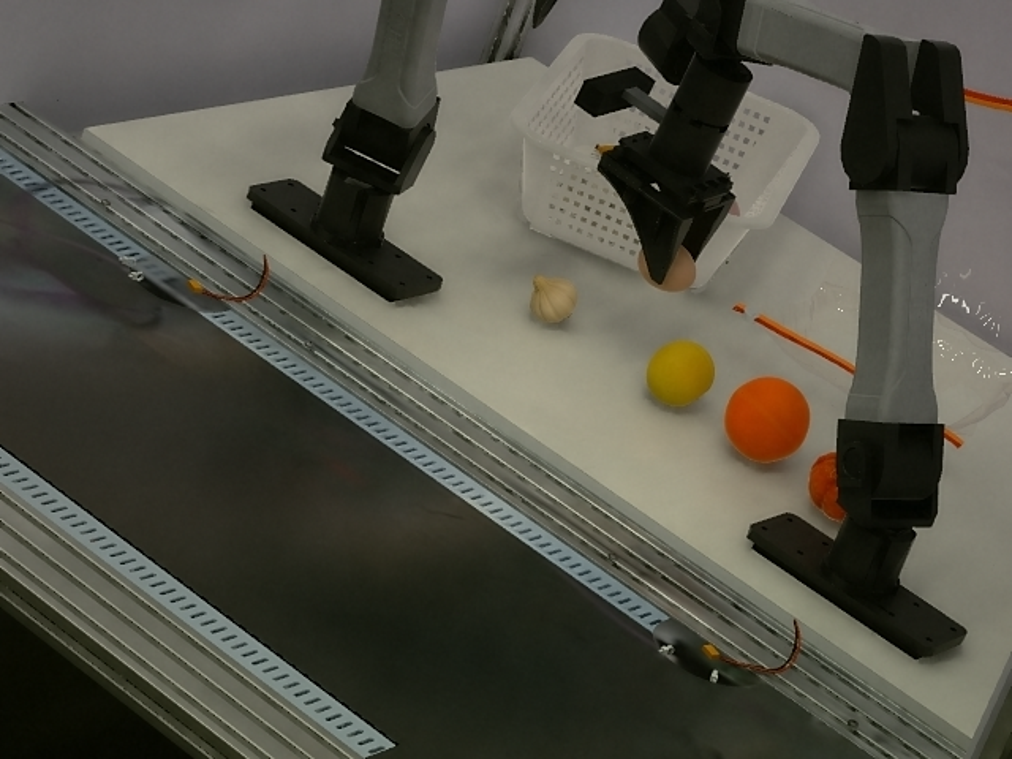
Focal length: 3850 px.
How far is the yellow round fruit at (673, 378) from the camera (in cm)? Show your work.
Actual size ≈ 6.3 cm
Edge pixels: (656, 396), (705, 347)
Apparent size = √((705 − 656)² + (396 − 347)²) = 69 px
Distance = focal length × actual size / apparent size = 3850 × 6.3 / 69 = 351.5 cm
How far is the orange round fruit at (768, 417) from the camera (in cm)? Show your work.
Actual size ≈ 7.7 cm
Edge pixels: (736, 449), (797, 389)
Apparent size = √((797 − 736)² + (449 − 389)²) = 86 px
Distance = focal length × actual size / apparent size = 3850 × 7.7 / 86 = 344.7 cm
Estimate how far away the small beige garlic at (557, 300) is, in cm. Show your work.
Actual size ≈ 4.2 cm
Edge pixels: (531, 297), (576, 303)
Apparent size = √((576 − 531)² + (303 − 297)²) = 45 px
Distance = focal length × actual size / apparent size = 3850 × 4.2 / 45 = 359.3 cm
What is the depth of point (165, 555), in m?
2.964
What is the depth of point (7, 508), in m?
2.947
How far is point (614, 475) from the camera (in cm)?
334.3
